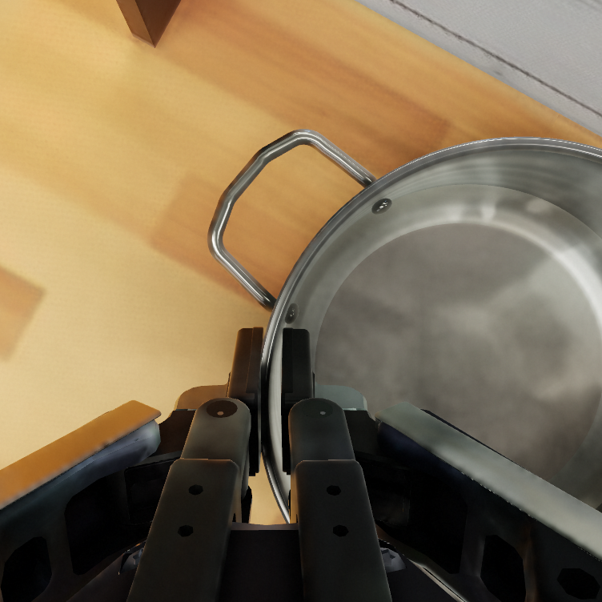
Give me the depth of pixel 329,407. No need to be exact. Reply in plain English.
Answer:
Looking through the camera, pixel 329,407 is about 14 cm away.
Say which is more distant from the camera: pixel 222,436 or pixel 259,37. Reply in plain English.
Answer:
Of pixel 222,436 and pixel 259,37, the one sitting further away is pixel 259,37.
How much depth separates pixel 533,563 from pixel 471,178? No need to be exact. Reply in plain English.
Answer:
From the viewpoint, pixel 471,178 is farther than pixel 533,563 by approximately 10 cm.
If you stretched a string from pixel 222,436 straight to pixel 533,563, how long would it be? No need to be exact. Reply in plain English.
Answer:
distance from pixel 222,436 to pixel 533,563 is roughly 6 cm
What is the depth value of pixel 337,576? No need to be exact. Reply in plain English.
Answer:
In camera coordinates, pixel 337,576 has a depth of 9 cm.
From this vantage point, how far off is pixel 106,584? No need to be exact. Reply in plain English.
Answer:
Seen from the camera, pixel 106,584 lies at a depth of 10 cm.
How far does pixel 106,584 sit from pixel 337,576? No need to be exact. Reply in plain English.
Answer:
Going straight from pixel 337,576 to pixel 106,584 covers 3 cm.
